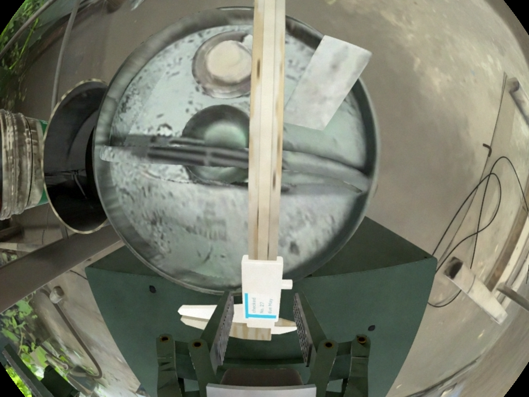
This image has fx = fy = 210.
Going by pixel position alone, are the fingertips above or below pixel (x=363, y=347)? Above
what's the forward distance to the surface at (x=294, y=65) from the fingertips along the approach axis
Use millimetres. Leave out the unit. 8
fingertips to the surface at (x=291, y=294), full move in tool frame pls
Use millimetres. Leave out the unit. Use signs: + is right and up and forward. (32, -25, 60)
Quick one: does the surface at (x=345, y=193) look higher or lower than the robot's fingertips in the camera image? Higher
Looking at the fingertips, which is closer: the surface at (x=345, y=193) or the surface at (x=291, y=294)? surface at (x=291, y=294)
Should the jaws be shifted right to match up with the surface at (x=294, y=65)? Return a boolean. True
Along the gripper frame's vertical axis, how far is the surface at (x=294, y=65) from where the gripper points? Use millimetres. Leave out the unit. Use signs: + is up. 212
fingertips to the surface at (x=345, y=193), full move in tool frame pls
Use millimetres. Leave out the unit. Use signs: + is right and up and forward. (73, 95, 15)
